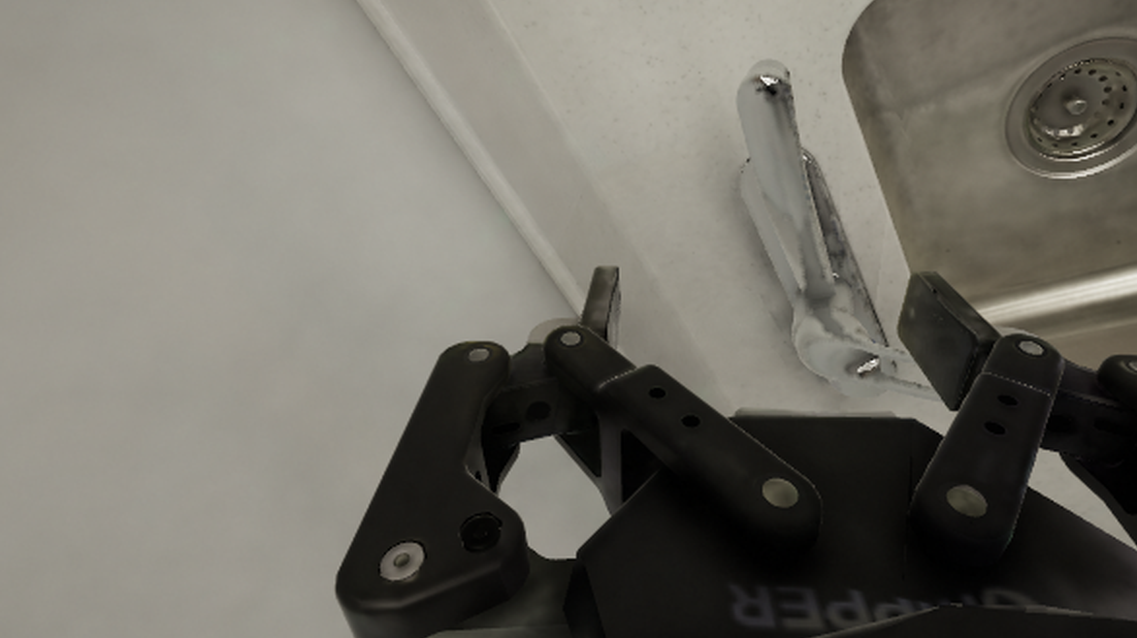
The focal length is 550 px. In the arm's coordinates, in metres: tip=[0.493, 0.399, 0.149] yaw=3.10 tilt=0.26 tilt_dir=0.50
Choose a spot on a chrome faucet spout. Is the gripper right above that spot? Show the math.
Chrome faucet spout: pixel (763, 138)
Where the gripper would land: (778, 146)
Offset right in the picture: about -0.007 m
Offset up in the picture: about 0.003 m
Picture right, in the arm's axes = (cos(yaw), sin(yaw)) = (cos(3.10), sin(3.10)) = (-0.999, 0.042)
Picture up, in the arm's axes = (-sin(yaw), cos(yaw)) = (-0.042, -0.999)
Move = offset right * picture right + offset up * picture up = -0.007 * (-0.999, 0.042) + 0.003 * (-0.042, -0.999) = (0.007, -0.003) m
Target = tip + move = (0.493, 0.399) + (0.007, -0.003) = (0.500, 0.396) m
Distance to move = sqrt(0.007^2 + (-0.003)^2) = 0.008 m
Lined up (within 0.02 m)? 0.008 < 0.02, so yes
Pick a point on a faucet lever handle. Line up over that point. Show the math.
Faucet lever handle: pixel (837, 334)
Where the gripper would land: (778, 146)
Offset right in the picture: about 0.056 m
Offset up in the picture: about -0.141 m
Picture right, in the arm's axes = (cos(yaw), sin(yaw)) = (cos(3.10), sin(3.10)) = (-0.999, 0.042)
Picture up, in the arm's axes = (-sin(yaw), cos(yaw)) = (-0.042, -0.999)
Move = offset right * picture right + offset up * picture up = 0.056 * (-0.999, 0.042) + (-0.141) * (-0.042, -0.999) = (-0.050, 0.143) m
Target = tip + move = (0.493, 0.399) + (-0.050, 0.143) = (0.443, 0.542) m
Distance to move = sqrt((-0.050)^2 + 0.143^2) = 0.151 m
Lined up before moving (within 0.02 m)? 0.151 >= 0.02, so no
